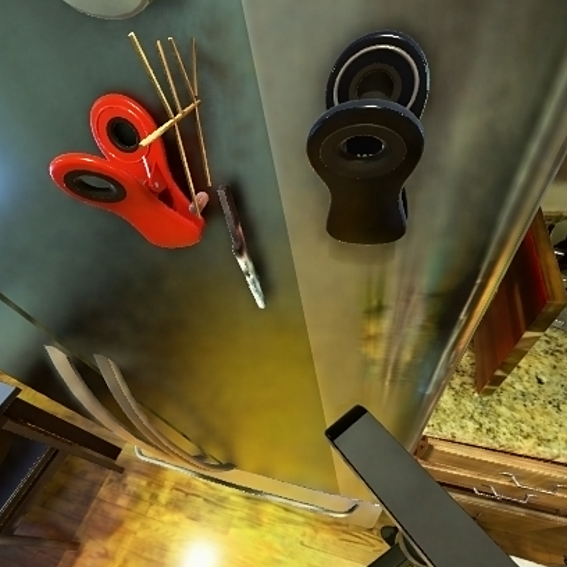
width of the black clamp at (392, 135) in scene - 31 millimeters
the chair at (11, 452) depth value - 1314 millimeters
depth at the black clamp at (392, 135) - 81 millimeters
